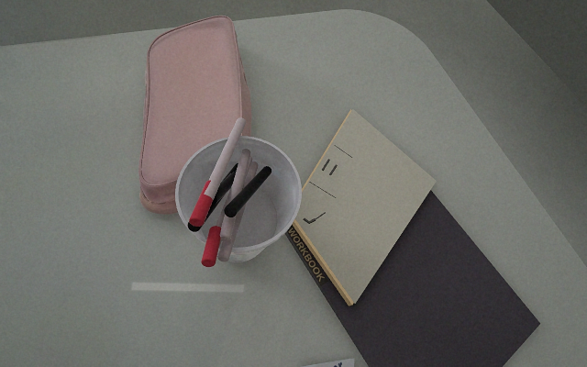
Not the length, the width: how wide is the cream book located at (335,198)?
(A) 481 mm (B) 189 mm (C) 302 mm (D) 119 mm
D

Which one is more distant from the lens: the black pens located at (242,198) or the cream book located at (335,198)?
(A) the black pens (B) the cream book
B

